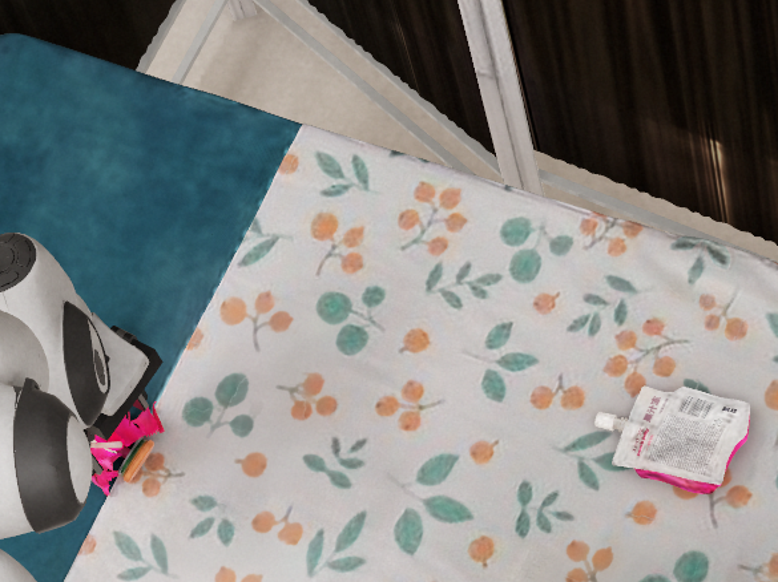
Quick check: width of the white pouch at (694, 433)? Use a full sentence.
The width of the white pouch at (694, 433) is 12cm.

